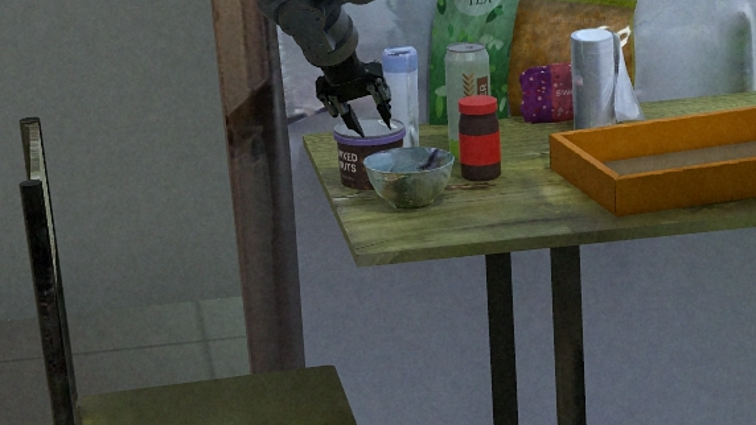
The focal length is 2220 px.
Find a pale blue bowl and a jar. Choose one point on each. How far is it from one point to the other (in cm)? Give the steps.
Pale blue bowl: pixel (401, 173), depth ≈ 297.0 cm
Jar: pixel (475, 165), depth ≈ 310.6 cm
Gap across the image ≈ 11.1 cm
Depth gap = 310.6 - 297.0 = 13.6 cm
Distance = sqrt(gap across the image^2 + depth gap^2) = sqrt(11.1^2 + 13.6^2) = 17.6 cm
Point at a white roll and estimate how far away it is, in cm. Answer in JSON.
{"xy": [592, 71], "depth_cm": 323.7}
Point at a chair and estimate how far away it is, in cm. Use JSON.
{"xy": [274, 413], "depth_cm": 315.2}
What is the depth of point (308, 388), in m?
3.234
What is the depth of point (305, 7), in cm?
271.9
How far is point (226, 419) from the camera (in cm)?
314.5
